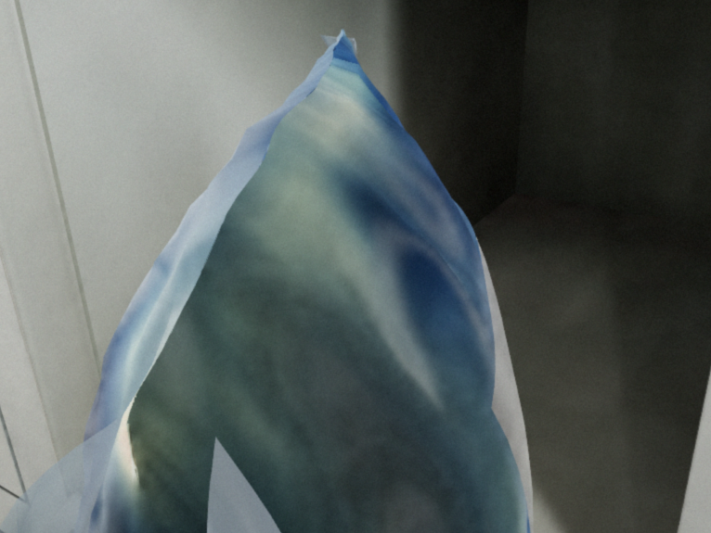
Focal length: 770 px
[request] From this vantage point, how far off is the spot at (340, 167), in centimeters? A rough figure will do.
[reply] Looks like 4cm.
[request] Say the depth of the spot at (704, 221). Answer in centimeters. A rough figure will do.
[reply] 53cm.
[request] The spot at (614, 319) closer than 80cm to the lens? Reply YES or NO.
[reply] YES.
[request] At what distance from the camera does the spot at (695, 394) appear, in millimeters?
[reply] About 354mm.
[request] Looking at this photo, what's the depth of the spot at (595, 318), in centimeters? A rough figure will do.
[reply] Somewhere near 42cm.
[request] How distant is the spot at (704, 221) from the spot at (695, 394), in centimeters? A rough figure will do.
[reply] It's about 21cm.
